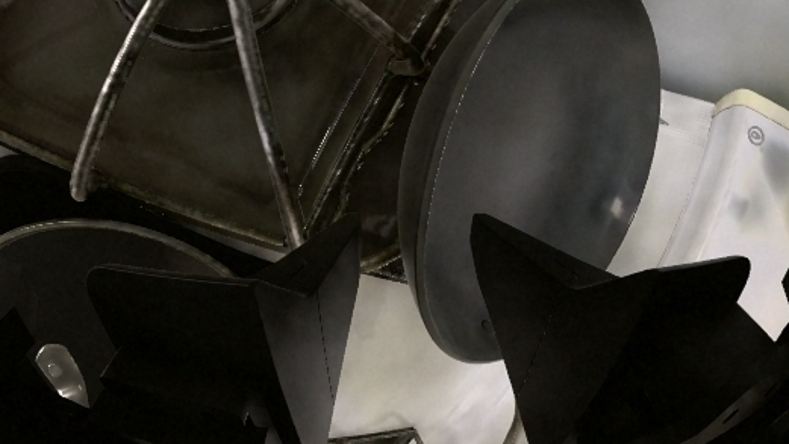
(1) From the jaws, how far left or right is the grate at (x=399, y=61)? (Unit: cm)
Solution: 0.3 cm to the left
(2) Report the depth value at the grate at (x=399, y=61). (Unit: cm)
Solution: 15.9 cm
(3) Point (x=74, y=75) sideways from the fingers: how far? (Unit: cm)
Solution: 14.8 cm to the left
